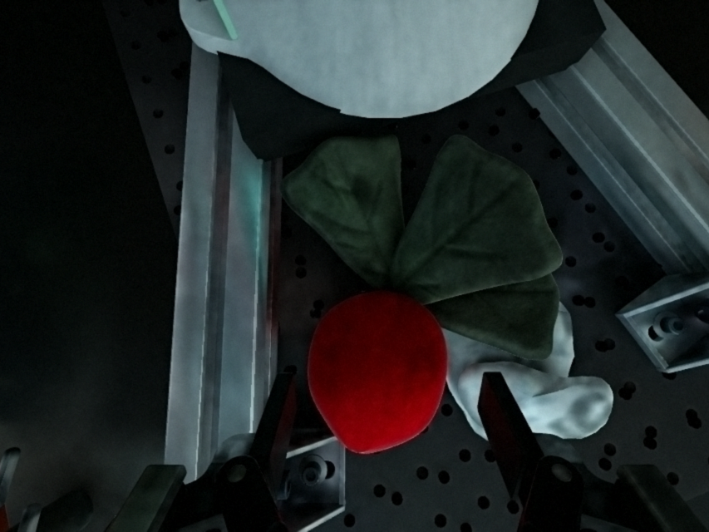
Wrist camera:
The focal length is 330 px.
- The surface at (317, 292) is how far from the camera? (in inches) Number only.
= 7.7
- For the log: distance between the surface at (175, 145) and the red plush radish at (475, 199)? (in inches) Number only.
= 7.3
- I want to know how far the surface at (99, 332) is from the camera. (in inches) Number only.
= 8.3
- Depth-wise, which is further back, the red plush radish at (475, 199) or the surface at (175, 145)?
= surface at (175, 145)
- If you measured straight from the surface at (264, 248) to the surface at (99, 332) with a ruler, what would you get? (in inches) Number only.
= 5.1
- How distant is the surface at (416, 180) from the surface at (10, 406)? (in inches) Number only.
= 11.0
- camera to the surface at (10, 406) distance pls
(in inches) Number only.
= 8.1
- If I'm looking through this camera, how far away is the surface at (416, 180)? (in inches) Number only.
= 7.9
